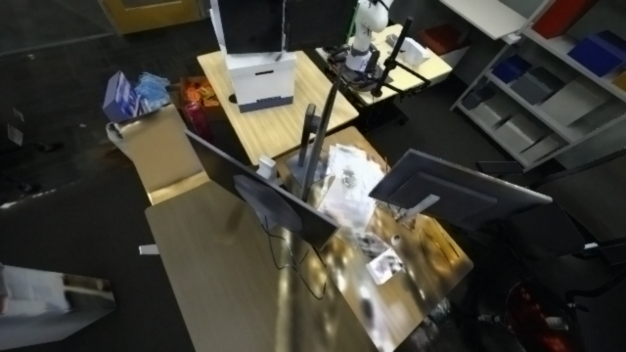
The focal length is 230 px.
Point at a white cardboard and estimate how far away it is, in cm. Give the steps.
Position in the image: (243, 63)
Edges: (224, 61), (297, 65)
Span in the image = √((297 − 224)² + (65 − 61)²) = 73 px
True span ≈ 35.8 cm
Depth = focal length × true span ÷ span in the image = 230 × 35.8 ÷ 73 = 112.8 cm
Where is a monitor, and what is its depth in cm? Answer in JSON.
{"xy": [308, 171], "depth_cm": 76.1}
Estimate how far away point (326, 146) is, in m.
1.40
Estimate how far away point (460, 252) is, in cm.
118.7
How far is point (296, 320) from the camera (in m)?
0.95
